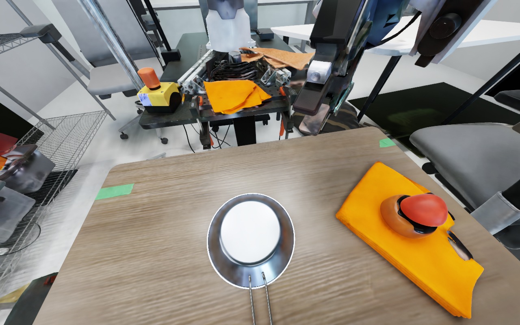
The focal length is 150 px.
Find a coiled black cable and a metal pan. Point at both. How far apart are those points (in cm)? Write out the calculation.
Coiled black cable: at (250, 67), depth: about 53.7 cm
Metal pan: at (236, 247), depth: about 20.4 cm
Gap across the image: about 44.9 cm
Depth gap = 53.7 - 20.4 = 33.3 cm
Straight-line distance = sqrt(gap across the image^2 + depth gap^2) = sqrt(44.9^2 + 33.3^2) = 55.9 cm
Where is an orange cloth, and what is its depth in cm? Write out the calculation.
Pixel: (234, 92)
Edge pixels: (208, 98), (270, 95)
Size in pixels = sqrt((270 - 208)^2 + (98 - 95)^2) = 62 px
Physical size: about 17.6 cm
Depth = focal length * physical size / size in pixels = 150 * 17.6 / 62 = 42.6 cm
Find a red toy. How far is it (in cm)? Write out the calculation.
Pixel: (419, 213)
Edge pixels: (424, 193), (424, 224)
Size in pixels = 224 - 193 = 31 px
Physical size: about 3.9 cm
Depth = focal length * physical size / size in pixels = 150 * 3.9 / 31 = 18.9 cm
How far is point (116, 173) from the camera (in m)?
0.31
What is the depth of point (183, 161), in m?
0.33
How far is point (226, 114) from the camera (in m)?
0.43
